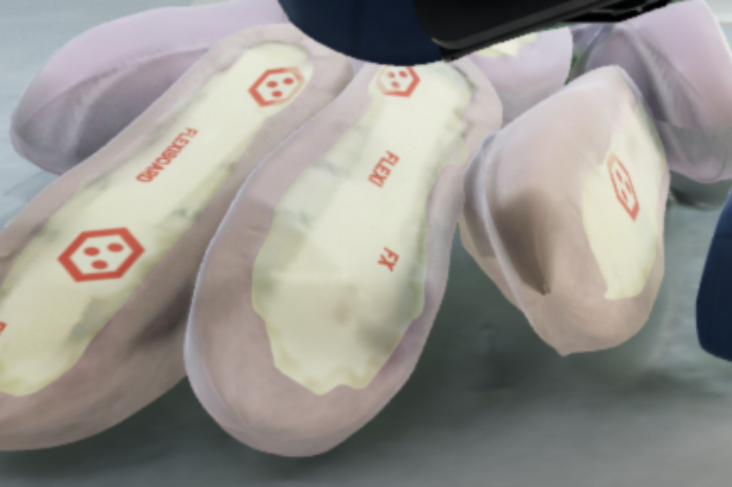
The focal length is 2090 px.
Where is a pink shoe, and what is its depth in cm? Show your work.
Pixel: (316, 348)
Endpoints: (232, 201), (445, 286)
Apparent size = sqrt((445 - 232)^2 + (286 - 201)^2) = 229 px
Physical size ≈ 8.7 cm
Distance = focal length * physical size / apparent size = 2090 * 8.7 / 229 = 79.4 cm
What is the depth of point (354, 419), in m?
0.754
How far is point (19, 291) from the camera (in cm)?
78.4
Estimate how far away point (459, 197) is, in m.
0.852
